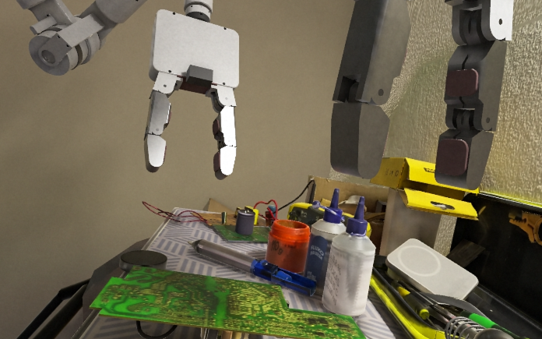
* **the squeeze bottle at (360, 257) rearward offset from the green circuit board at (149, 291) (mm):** 98
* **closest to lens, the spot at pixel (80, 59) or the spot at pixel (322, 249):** spot at pixel (322, 249)
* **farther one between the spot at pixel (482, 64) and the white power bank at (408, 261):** white power bank at (408, 261)
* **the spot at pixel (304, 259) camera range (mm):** 556
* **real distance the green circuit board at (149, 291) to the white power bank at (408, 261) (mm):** 360
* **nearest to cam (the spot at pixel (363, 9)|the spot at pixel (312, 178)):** spot at pixel (363, 9)
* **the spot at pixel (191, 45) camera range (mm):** 671
